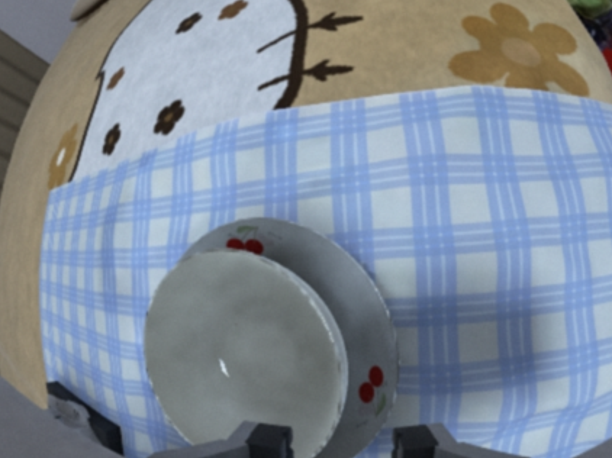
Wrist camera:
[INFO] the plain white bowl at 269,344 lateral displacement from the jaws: Left by 54 millimetres
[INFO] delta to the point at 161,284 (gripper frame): Left by 116 millimetres, then up by 50 millimetres, then forward by 74 millimetres
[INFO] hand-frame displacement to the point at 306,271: Left by 27 millimetres, then up by 65 millimetres, then forward by 117 millimetres
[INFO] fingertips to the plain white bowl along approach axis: 118 millimetres
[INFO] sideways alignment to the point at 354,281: Right by 6 millimetres
